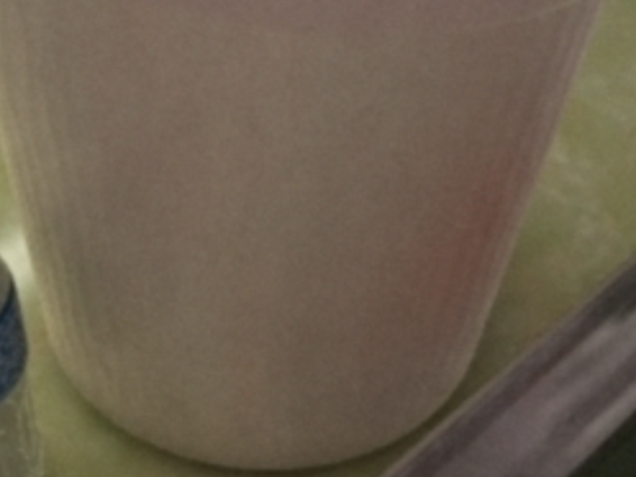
Hey, which is nearer the camera, the spot at <455, 339> or the spot at <21, 32>? Return JSON.
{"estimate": "spot at <21, 32>"}
Can you tell how far the spot at <229, 278> is from the camera (centimeters)? Return JSON.
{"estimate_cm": 39.6}
Which is at a greater distance from the camera, the spot at <403, 80> or the spot at <88, 293>? Return JSON.
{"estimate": "spot at <88, 293>"}
For this image, determine the depth of the spot at <339, 437>. Report lengths in centimeters. Return JSON.
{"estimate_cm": 48.6}
How far is it from the spot at <509, 237> over to the bin @ <224, 167> (centimeters)? Return JSON.
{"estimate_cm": 14.9}
For this image, determine the depth of the bin @ <224, 167>. Report lengths in centimeters. Return JSON.
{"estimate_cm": 35.5}
Give an estimate of the distance between the spot at <21, 32> and the spot at <455, 339>. Report lengths in centimeters. Return JSON.
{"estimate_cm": 23.1}
